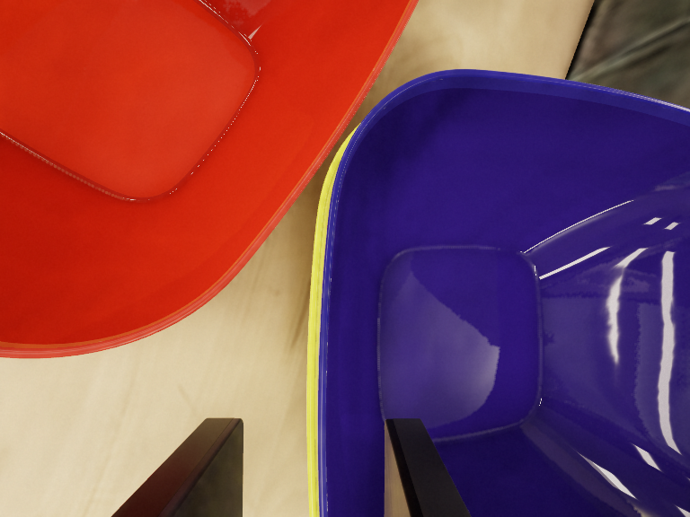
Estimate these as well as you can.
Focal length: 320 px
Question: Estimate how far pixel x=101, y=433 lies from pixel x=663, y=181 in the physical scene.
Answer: Around 27.2 cm.

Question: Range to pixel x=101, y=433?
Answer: Around 13.7 cm.

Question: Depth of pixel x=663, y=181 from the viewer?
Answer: Around 14.9 cm.

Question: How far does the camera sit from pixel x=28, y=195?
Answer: Around 11.8 cm.

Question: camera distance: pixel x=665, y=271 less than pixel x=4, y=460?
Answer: No.

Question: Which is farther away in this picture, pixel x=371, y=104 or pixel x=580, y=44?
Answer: Pixel x=580, y=44.

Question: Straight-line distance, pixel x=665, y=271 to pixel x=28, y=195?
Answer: Around 27.8 cm.

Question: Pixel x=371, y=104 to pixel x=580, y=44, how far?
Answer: Around 18.4 cm.

